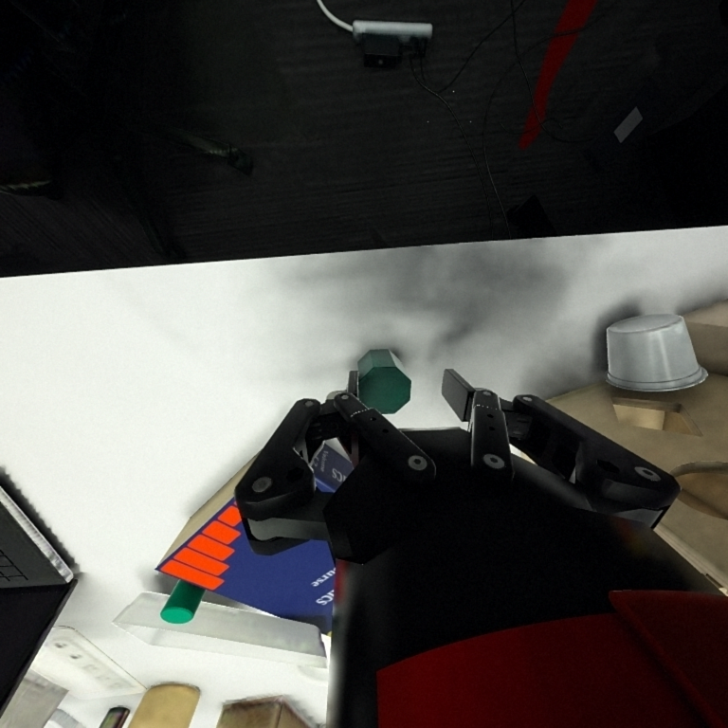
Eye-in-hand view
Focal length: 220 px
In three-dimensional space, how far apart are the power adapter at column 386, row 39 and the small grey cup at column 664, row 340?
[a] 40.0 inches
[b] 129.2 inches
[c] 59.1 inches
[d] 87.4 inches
a

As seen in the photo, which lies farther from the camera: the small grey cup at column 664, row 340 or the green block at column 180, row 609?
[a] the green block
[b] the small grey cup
a

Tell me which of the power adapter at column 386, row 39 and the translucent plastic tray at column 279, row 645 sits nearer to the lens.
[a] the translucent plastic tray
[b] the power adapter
a

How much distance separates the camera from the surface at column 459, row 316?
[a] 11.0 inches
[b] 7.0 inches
b

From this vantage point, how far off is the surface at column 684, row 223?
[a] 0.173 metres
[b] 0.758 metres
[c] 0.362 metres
b

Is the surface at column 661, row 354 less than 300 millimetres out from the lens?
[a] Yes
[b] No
a

